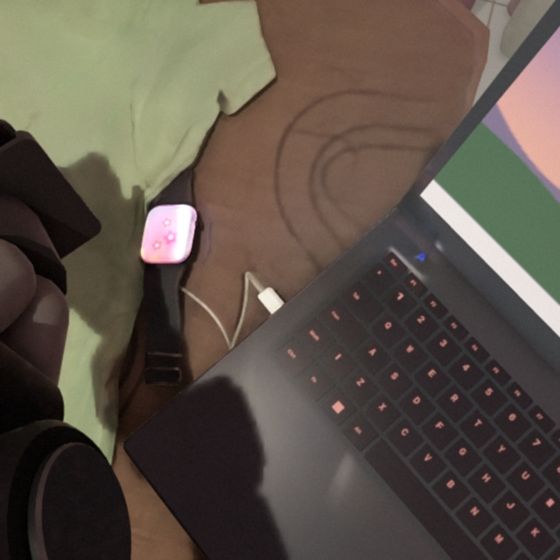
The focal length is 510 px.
<question>Find the distance between the smartwatch at [171, 220] and the camera. Use centimeters. Number only.</question>
<answer>34.2</answer>
<question>Find the distance between the surface at [485, 408] and the camera. Use centimeters. Number only.</question>
<answer>29.6</answer>
<question>Find the distance between the white charging cable at [271, 300] and the camera. Use centimeters. Number only.</question>
<answer>31.9</answer>
<question>Find the distance between the surface at [94, 360] and the camera. Use centimeters. Number only.</question>
<answer>33.0</answer>
